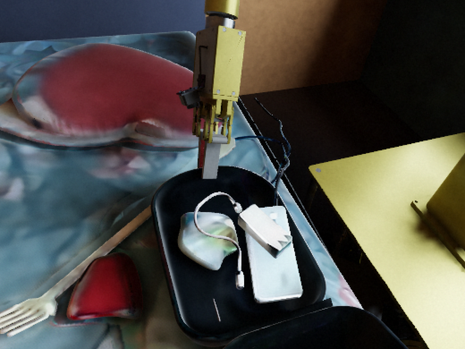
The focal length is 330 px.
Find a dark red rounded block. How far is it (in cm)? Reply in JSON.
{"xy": [114, 276], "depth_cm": 42.3}
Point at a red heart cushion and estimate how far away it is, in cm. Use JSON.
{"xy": [112, 106], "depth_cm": 57.5}
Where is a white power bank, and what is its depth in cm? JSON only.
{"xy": [275, 283], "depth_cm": 42.7}
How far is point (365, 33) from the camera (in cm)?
145.8
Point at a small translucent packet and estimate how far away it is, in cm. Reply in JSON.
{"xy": [212, 256], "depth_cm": 43.2}
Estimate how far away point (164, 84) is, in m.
0.61
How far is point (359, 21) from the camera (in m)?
1.40
